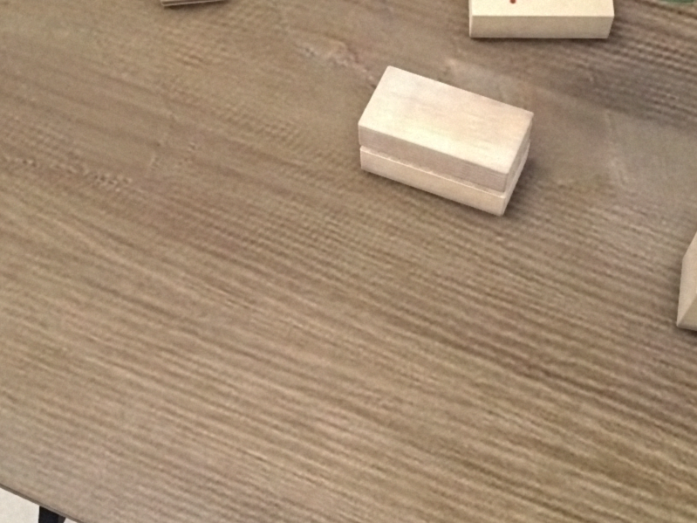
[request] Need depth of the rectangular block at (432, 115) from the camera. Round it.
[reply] 15 inches
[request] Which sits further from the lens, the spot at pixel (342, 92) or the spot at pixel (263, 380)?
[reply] the spot at pixel (342, 92)
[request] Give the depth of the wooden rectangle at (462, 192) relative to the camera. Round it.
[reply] 15 inches
